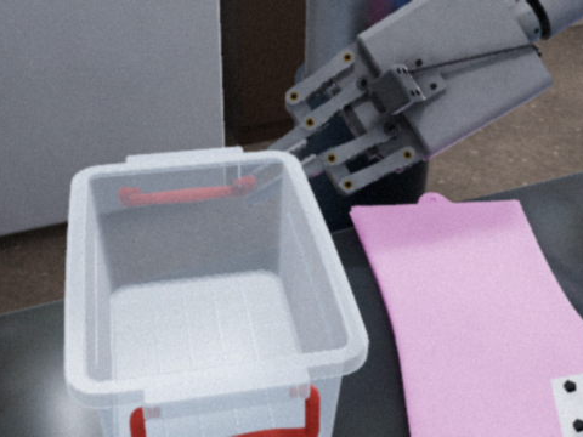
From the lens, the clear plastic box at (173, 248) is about 0.54 meters away.
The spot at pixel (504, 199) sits 0.65 meters from the camera.
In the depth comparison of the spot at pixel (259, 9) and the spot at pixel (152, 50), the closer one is the spot at pixel (152, 50).
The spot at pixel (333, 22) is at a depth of 0.79 meters.
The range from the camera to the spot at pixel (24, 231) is 1.95 meters.
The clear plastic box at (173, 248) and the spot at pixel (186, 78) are 1.41 meters apart.
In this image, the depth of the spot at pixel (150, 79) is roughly 1.86 meters.
